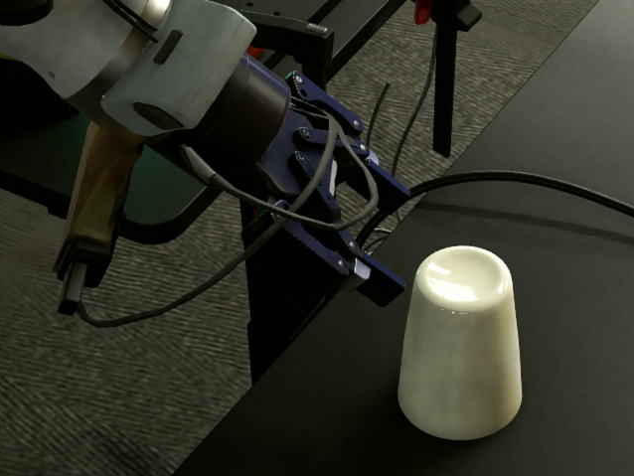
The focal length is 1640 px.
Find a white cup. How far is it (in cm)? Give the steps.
Position in the image: (483, 391)
Endpoints: (459, 246), (459, 440)
Apparent size = 440 − 246 = 194 px
Actual size ≈ 12.5 cm
Distance from the camera = focal length × actual size ÷ apparent size = 1640 × 12.5 ÷ 194 = 105.7 cm
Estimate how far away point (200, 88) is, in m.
0.83
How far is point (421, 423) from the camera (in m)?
1.05
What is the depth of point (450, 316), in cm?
98.4
